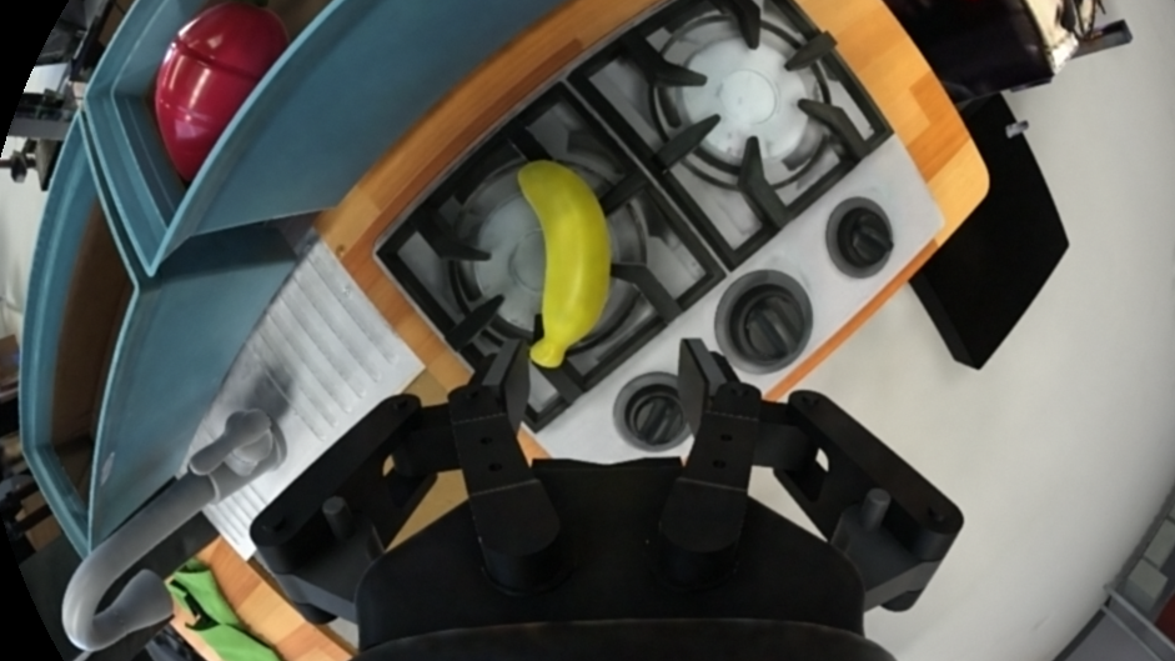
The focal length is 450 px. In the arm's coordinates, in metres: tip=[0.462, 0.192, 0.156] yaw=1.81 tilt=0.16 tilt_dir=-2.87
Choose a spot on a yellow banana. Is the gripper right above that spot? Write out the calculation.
Yellow banana: pixel (578, 253)
Where the gripper would land: (603, 322)
Gap right in the image ≈ -0.009 m
Gap up in the image ≈ 0.038 m
Image right, in the arm's axes = (cos(yaw), sin(yaw)) = (cos(1.81), sin(1.81)) = (-0.237, 0.972)
Image up, in the arm's axes = (-sin(yaw), cos(yaw)) = (-0.972, -0.237)
Move = gap right × image right + gap up × image up = -0.009 × (-0.237, 0.972) + 0.038 × (-0.972, -0.237) = (-0.035, -0.018) m
New position = tip + move = (0.462, 0.192) + (-0.035, -0.018) = (0.427, 0.174) m
Length of the move = √((-0.035)² + (-0.018)²) = 0.039 m
Lined up (within 0.02 m)? 0.039 ≥ 0.02, so no
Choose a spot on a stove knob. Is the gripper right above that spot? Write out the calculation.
Stove knob: pixel (656, 409)
Where the gripper would land: (603, 322)
Gap right in the image ≈ 0.028 m
Gap up in the image ≈ -0.044 m
Image right, in the arm's axes = (cos(yaw), sin(yaw)) = (cos(1.81), sin(1.81)) = (-0.237, 0.972)
Image up, in the arm's axes = (-sin(yaw), cos(yaw)) = (-0.972, -0.237)
Move = gap right × image right + gap up × image up = 0.028 × (-0.237, 0.972) + (-0.044) × (-0.972, -0.237) = (0.036, 0.038) m
New position = tip + move = (0.462, 0.192) + (0.036, 0.038) = (0.498, 0.230) m
Length of the move = √(0.036² + 0.038²) = 0.052 m
Lined up (within 0.02 m)? 0.052 ≥ 0.02, so no
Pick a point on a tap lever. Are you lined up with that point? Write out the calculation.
Tap lever: pixel (252, 424)
Where the gripper would land: (603, 322)
Gap right in the image ≈ -0.217 m
Gap up in the image ≈ -0.052 m
Image right, in the arm's axes = (cos(yaw), sin(yaw)) = (cos(1.81), sin(1.81)) = (-0.237, 0.972)
Image up, in the arm's axes = (-sin(yaw), cos(yaw)) = (-0.972, -0.237)
Move = gap right × image right + gap up × image up = -0.217 × (-0.237, 0.972) + (-0.052) × (-0.972, -0.237) = (0.102, -0.199) m
New position = tip + move = (0.462, 0.192) + (0.102, -0.199) = (0.564, -0.007) m
Length of the move = √(0.102² + (-0.199)²) = 0.224 m
Lined up (within 0.02 m)? 0.224 ≥ 0.02, so no
